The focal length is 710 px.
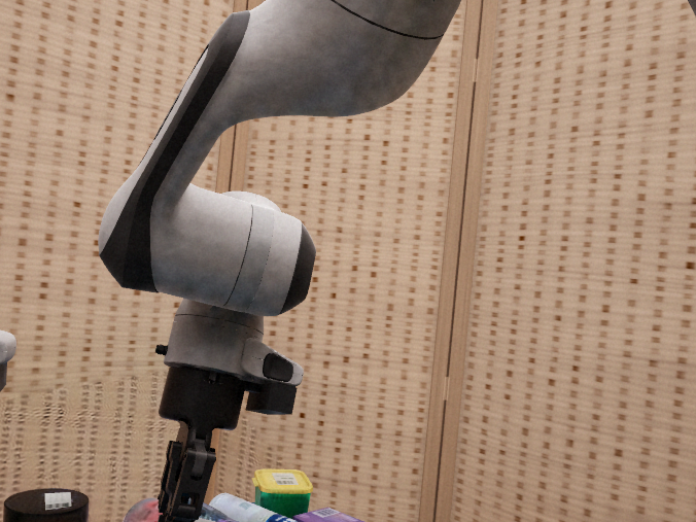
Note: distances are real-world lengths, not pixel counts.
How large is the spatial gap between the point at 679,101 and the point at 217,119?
0.84 metres

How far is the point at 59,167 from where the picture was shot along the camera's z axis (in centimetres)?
122.6

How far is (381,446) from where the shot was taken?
1.35m

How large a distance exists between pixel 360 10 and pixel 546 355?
891 mm

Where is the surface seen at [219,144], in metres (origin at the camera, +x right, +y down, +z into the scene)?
(-0.256, -0.233, 1.419)

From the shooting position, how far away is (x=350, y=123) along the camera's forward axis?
1383mm

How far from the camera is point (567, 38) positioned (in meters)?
1.22

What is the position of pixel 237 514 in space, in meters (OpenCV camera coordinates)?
(-0.143, 0.328, 0.916)

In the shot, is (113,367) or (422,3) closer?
(422,3)

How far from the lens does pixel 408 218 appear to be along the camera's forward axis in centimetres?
135.1

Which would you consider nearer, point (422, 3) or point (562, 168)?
point (422, 3)

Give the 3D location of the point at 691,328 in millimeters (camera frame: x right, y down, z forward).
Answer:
(506, 100, 1031)

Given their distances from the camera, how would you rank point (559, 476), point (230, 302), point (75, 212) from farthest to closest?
point (75, 212) → point (559, 476) → point (230, 302)

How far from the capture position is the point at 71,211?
48.91 inches

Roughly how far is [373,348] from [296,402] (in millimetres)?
188

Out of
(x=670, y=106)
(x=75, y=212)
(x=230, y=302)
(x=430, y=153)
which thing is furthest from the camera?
(x=430, y=153)

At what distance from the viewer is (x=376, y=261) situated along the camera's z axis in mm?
1361

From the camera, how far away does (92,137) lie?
1258mm

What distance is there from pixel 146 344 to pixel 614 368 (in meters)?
0.83

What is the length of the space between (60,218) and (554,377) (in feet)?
2.91

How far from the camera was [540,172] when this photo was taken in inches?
48.53

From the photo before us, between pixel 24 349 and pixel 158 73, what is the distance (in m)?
0.55

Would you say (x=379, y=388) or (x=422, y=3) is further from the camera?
(x=379, y=388)
